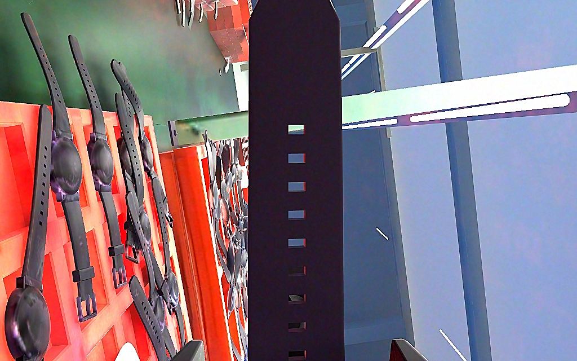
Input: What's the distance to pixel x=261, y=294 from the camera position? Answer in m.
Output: About 0.10 m
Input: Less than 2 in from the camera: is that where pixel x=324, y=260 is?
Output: No
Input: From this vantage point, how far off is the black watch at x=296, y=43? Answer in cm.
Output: About 10 cm
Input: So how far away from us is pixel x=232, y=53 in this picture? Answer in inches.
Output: About 76 in
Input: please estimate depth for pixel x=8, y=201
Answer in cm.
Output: About 28 cm
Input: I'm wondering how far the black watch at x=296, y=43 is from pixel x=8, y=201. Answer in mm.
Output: About 256 mm
